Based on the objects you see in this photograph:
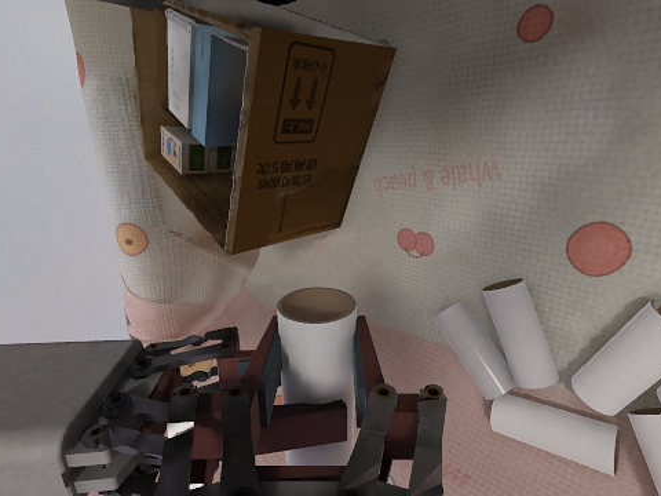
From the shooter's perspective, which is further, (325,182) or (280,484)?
(325,182)

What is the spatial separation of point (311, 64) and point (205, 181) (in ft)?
0.937

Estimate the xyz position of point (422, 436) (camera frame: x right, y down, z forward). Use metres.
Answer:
(0.029, 0.060, 0.111)

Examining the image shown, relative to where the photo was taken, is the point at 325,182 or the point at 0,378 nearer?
the point at 0,378

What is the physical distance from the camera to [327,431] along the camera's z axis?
0.175 metres

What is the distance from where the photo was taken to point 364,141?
1.546ft

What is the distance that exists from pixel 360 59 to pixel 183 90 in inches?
10.81

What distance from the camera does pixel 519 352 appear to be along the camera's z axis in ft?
1.111

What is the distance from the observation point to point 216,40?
44.0 cm

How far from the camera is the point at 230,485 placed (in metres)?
0.096

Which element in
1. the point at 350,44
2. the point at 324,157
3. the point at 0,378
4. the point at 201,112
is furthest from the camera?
the point at 201,112

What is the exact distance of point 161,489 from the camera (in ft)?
0.316

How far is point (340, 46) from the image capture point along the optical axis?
1.169 feet

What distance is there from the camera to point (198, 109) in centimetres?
50.3

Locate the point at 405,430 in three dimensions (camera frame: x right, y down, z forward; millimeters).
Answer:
(28, 67, 129)

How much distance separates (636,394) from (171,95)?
0.665m

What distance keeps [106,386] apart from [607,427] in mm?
388
